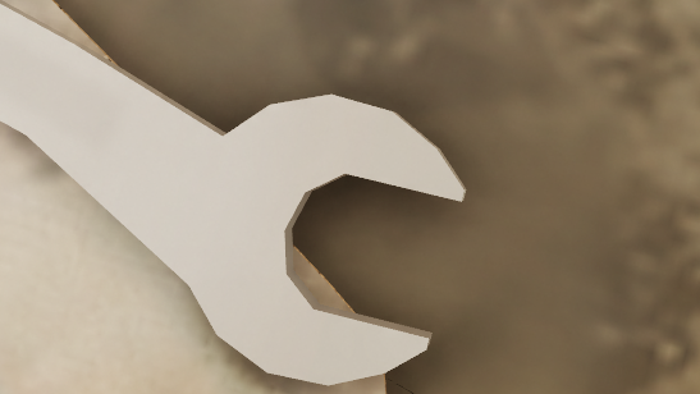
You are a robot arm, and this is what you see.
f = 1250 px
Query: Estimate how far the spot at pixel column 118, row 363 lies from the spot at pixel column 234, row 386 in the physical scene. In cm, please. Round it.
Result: 2
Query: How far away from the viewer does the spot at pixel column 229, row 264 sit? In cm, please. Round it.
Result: 22
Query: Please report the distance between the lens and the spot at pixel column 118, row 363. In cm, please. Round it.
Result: 23
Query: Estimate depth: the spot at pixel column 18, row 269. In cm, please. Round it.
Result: 23
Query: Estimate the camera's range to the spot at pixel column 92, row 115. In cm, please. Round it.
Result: 22
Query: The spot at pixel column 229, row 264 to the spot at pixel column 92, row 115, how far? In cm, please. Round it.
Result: 4
